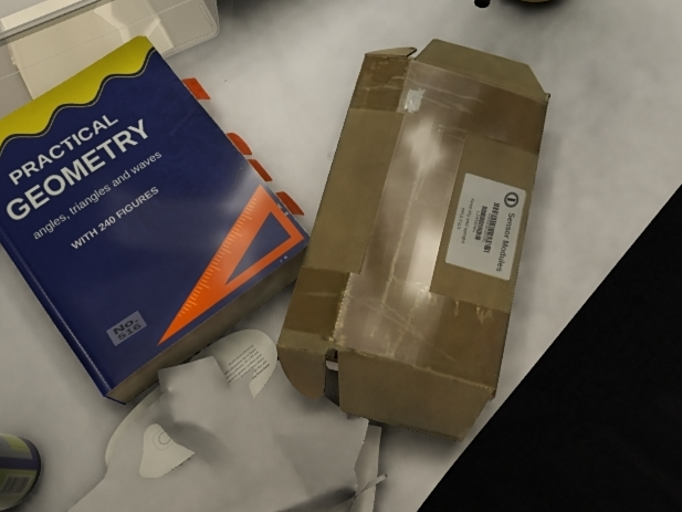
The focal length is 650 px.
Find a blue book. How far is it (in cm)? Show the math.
Pixel: (147, 253)
Endpoints: (48, 90), (223, 332)
Size in pixels = sqrt((223 - 48)^2 + (332 - 90)^2) = 299 px
Actual size ≈ 24.7 cm
Distance = focal length * actual size / size in pixels = 650 * 24.7 / 299 = 53.7 cm
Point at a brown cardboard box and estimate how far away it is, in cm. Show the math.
Pixel: (447, 212)
Endpoints: (372, 420), (474, 49)
Size in pixels = sqrt((474 - 372)^2 + (420 - 49)^2) = 385 px
Actual size ≈ 31.0 cm
Distance = focal length * actual size / size in pixels = 650 * 31.0 / 385 = 52.3 cm
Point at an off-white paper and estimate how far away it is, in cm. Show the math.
Pixel: (255, 343)
Endpoints: (214, 342), (273, 372)
Size in pixels = sqrt((273 - 214)^2 + (372 - 342)^2) = 66 px
Actual size ≈ 5.3 cm
Distance = focal length * actual size / size in pixels = 650 * 5.3 / 66 = 52.2 cm
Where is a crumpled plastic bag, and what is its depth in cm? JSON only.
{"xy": [289, 469], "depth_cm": 46.7}
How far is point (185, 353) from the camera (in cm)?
49.5
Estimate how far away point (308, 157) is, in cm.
57.1
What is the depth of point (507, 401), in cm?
121.2
